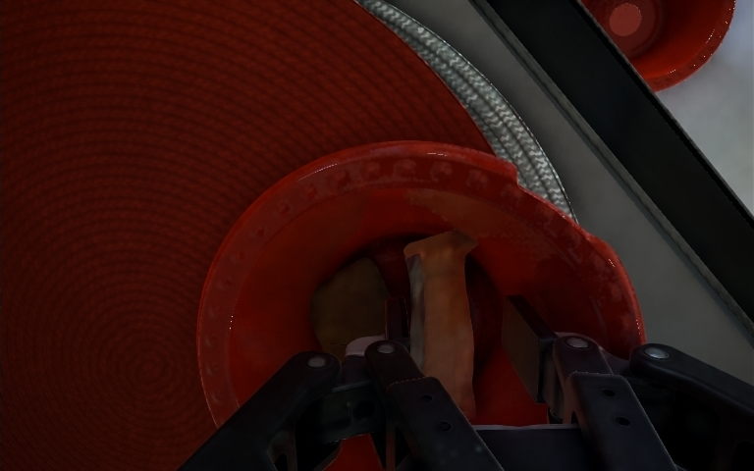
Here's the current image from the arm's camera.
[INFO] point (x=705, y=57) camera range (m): 0.41
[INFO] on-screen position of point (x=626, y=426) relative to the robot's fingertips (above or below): below
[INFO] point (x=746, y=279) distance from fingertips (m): 0.14
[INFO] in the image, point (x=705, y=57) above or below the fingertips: above
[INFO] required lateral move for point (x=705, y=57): right
